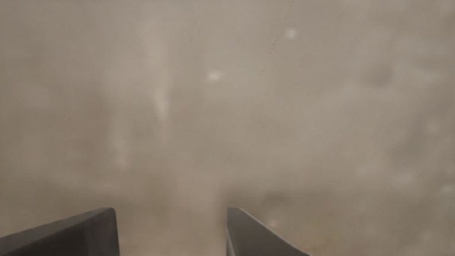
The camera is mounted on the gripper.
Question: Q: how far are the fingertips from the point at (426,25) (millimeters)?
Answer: 86

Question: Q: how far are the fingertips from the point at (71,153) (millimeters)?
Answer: 56

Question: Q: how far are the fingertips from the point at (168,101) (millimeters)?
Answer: 47

